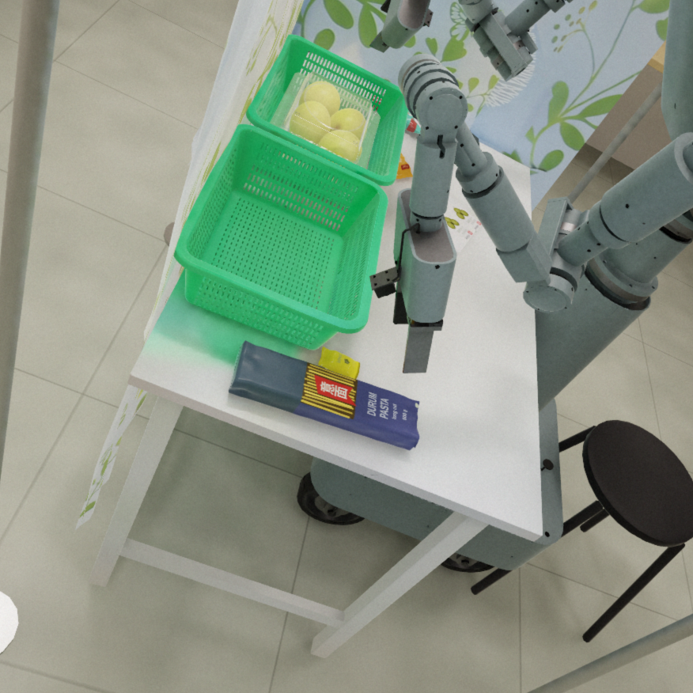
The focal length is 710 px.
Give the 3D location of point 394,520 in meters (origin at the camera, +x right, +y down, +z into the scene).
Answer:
(0.103, 0.374, 1.513)

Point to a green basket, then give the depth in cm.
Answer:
(350, 240), 117.4 cm

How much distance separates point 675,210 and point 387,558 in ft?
3.912

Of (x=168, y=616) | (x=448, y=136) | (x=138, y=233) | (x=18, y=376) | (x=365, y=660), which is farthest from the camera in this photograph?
(x=138, y=233)

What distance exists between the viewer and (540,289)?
0.947m

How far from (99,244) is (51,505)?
2.619 ft

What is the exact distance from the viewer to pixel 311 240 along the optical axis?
3.866 feet

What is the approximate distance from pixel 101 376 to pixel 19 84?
130.4 centimetres

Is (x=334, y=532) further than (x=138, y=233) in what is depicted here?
No

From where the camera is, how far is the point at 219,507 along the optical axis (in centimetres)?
164.2

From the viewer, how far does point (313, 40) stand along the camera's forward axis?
1.571 meters

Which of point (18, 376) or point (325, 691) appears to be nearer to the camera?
point (325, 691)

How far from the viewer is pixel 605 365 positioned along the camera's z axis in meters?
2.639

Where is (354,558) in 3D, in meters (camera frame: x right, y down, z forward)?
(0.018, 0.510, 1.699)

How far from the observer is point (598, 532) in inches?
82.05

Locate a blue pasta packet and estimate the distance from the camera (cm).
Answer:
(396, 421), 95.5 cm

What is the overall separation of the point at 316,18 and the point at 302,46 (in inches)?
7.76

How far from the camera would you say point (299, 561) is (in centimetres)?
163.7

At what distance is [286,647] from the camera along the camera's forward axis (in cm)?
149.9
